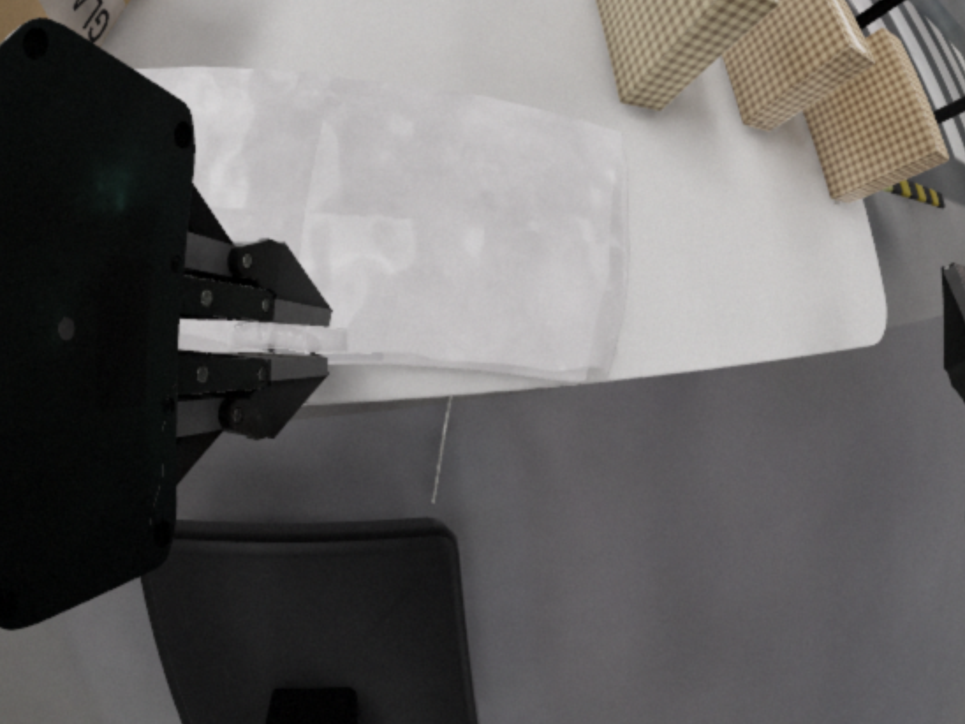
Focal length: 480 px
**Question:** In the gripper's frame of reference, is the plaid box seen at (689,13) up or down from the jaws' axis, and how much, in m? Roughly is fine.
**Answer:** Up 0.15 m

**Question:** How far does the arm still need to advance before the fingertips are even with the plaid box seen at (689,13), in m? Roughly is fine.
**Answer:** Around 0.02 m

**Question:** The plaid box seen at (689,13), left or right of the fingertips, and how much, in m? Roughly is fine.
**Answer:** Right 0.15 m

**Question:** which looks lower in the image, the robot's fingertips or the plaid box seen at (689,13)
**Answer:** The robot's fingertips

